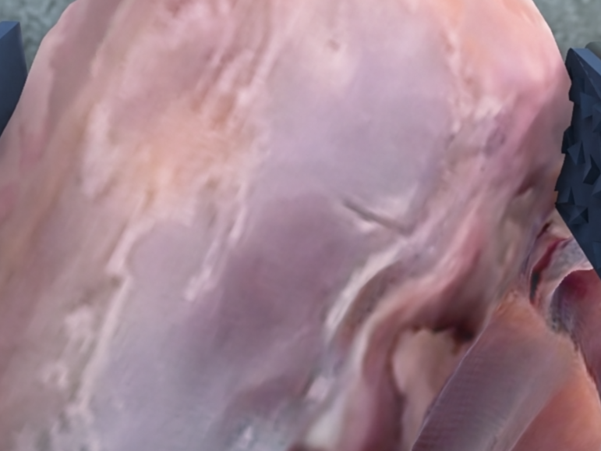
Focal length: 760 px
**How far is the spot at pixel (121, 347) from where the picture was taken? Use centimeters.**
about 7 centimeters

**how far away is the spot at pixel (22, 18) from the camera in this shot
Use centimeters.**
about 12 centimeters

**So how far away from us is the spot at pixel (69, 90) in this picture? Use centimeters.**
about 7 centimeters

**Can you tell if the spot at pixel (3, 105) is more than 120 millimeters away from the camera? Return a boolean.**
false

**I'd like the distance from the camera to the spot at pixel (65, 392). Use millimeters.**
about 68 millimeters

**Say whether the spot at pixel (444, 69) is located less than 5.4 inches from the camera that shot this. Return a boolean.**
true

